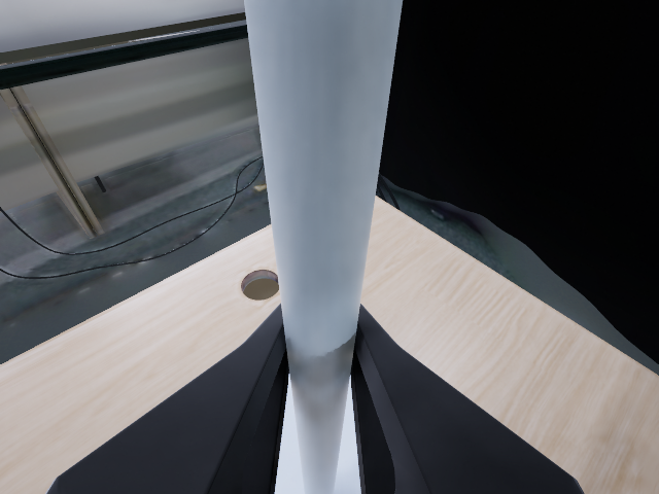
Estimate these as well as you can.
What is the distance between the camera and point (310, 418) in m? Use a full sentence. In this image, the depth of point (310, 418) is roughly 0.118m.
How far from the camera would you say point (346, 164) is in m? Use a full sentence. From where the picture was taken, point (346, 164) is about 0.050m away.
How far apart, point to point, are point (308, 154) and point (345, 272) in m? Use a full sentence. As the crow flies, point (308, 154) to point (345, 272) is 0.026m.
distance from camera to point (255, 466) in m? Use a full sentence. From the viewpoint of this photo, point (255, 466) is 0.087m away.
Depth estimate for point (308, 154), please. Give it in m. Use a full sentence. The distance between the camera and point (308, 154) comes out to 0.048m.
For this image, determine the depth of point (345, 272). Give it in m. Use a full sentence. Along the camera's viewing axis, point (345, 272) is 0.067m out.
